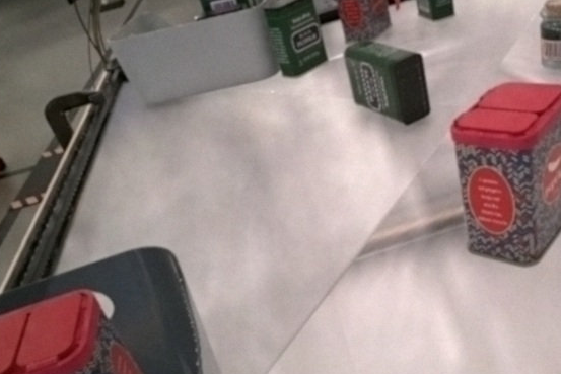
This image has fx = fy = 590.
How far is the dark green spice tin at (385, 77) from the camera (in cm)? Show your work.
Physical size ≈ 6.9 cm
Edge pixels: (381, 43), (392, 119)
Size in the image = √((392 − 381)² + (119 − 43)²) = 77 px
Distance = focal length × physical size ÷ size in the image = 590 × 6.9 ÷ 77 = 52.9 cm
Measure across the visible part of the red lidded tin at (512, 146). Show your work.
Physical size ≈ 10.2 cm
Edge pixels: (512, 82), (514, 265)
Size in the image = √((514 − 512)² + (265 − 82)²) = 183 px
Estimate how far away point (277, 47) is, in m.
0.673
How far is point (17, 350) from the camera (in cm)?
22.3
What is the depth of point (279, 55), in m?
0.678
